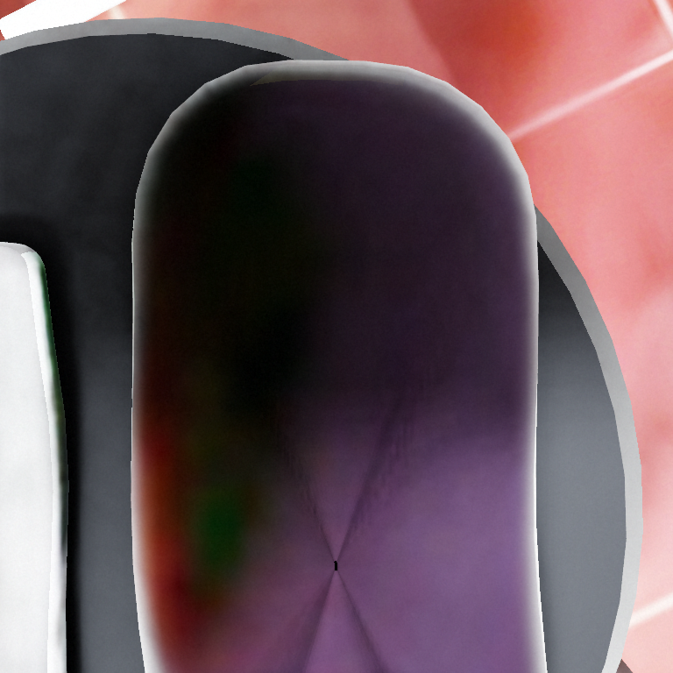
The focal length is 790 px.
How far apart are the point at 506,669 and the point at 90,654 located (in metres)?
0.102

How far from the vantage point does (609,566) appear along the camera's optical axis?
0.625ft

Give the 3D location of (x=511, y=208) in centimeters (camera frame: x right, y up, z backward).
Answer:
(3.3, 2.4, -14.7)

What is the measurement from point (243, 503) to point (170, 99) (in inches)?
3.93

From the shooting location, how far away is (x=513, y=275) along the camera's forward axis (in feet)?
0.481

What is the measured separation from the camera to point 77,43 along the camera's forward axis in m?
0.191

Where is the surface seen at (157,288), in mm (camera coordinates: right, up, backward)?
(-36, 10, -158)

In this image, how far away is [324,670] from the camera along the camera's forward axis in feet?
0.498

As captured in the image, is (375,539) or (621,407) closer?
(375,539)

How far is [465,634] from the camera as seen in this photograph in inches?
5.94

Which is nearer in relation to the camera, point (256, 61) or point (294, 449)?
point (294, 449)

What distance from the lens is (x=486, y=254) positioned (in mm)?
145

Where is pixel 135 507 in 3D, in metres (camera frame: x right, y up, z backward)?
(-0.040, -0.034, -0.155)

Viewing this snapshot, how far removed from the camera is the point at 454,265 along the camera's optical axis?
0.144 metres

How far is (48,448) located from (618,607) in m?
0.139

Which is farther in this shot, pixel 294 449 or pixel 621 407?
pixel 621 407

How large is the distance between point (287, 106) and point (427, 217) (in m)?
0.033

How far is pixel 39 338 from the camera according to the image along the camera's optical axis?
17.5 cm

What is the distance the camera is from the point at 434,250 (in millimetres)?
145

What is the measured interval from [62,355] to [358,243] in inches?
3.42
